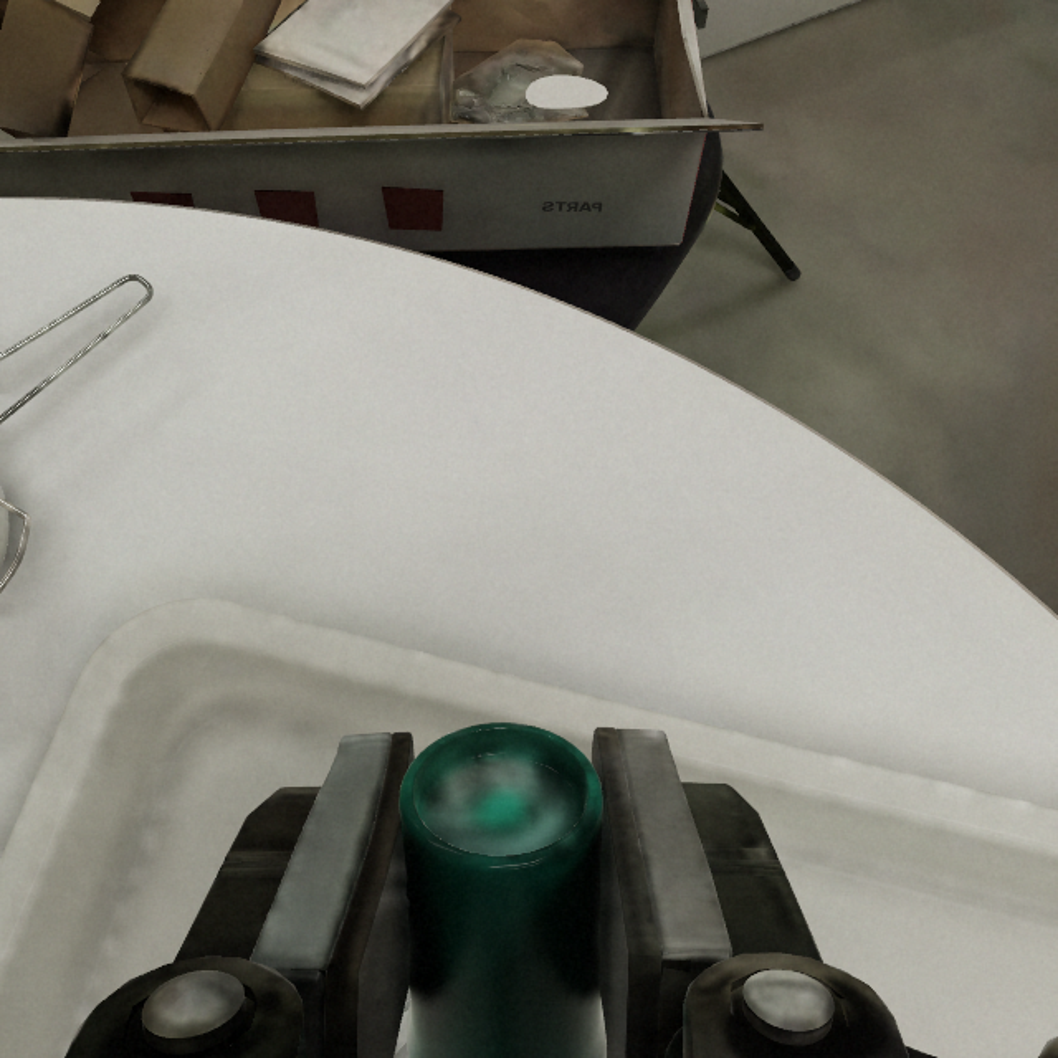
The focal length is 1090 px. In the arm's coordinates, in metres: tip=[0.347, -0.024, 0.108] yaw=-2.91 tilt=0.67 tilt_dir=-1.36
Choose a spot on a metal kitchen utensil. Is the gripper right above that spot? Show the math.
Metal kitchen utensil: pixel (78, 356)
Spot straight below the gripper: (513, 941)
Offset right in the picture ≈ -0.135 m
Offset up in the picture ≈ 0.168 m
Picture right, in the arm's axes = (cos(yaw), sin(yaw)) = (cos(-2.91), sin(-2.91)) = (-0.973, -0.230)
Picture up, in the arm's axes = (-sin(yaw), cos(yaw)) = (0.230, -0.973)
Move = offset right × picture right + offset up × picture up = -0.135 × (-0.973, -0.230) + 0.168 × (0.230, -0.973) = (0.170, -0.132) m
Target = tip + move = (0.347, -0.024) + (0.170, -0.132) = (0.517, -0.156) m
Distance to move = √(0.170² + (-0.132)²) = 0.215 m
Lined up (within 0.02 m)? 0.215 ≥ 0.02, so no
